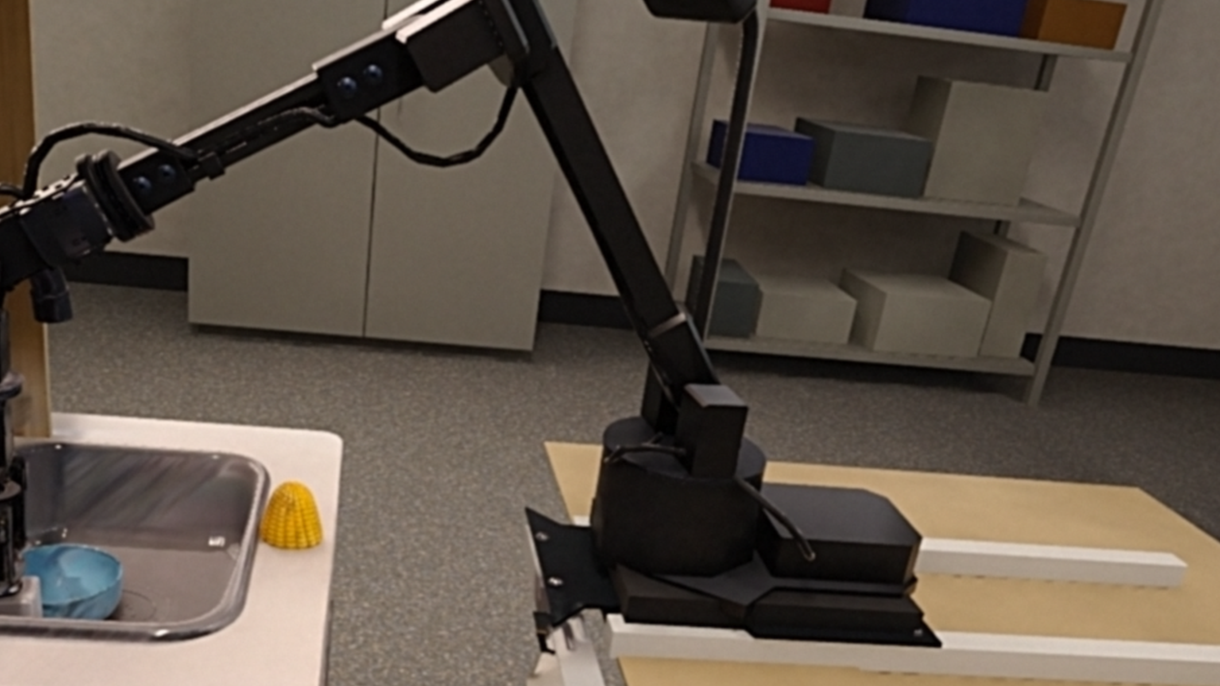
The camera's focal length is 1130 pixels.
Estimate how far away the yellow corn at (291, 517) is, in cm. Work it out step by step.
True span ~ 4.5 cm
Edges: (291, 481), (291, 551)
Span in pixels = 551 - 481 = 70 px
Distance from the camera = focal length * true span / span in pixels = 1130 * 4.5 / 70 = 72.6 cm
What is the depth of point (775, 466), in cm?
98.7
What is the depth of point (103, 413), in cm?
237.9
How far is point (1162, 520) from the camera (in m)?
0.972
